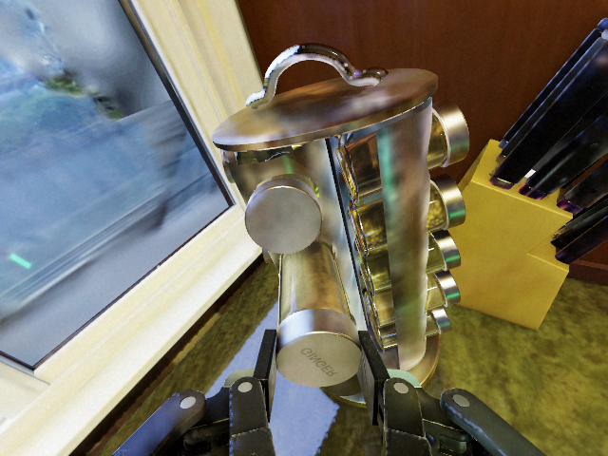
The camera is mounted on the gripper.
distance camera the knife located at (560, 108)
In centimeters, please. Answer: 19.7 centimeters
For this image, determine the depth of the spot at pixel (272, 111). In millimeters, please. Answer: 208 millimeters
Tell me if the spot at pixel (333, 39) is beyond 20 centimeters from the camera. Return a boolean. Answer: true
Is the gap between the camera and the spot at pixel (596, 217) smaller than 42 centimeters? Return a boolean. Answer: true
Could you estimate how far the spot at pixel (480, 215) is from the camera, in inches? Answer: 10.9 inches
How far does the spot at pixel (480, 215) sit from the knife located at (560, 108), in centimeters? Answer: 11.0 centimeters
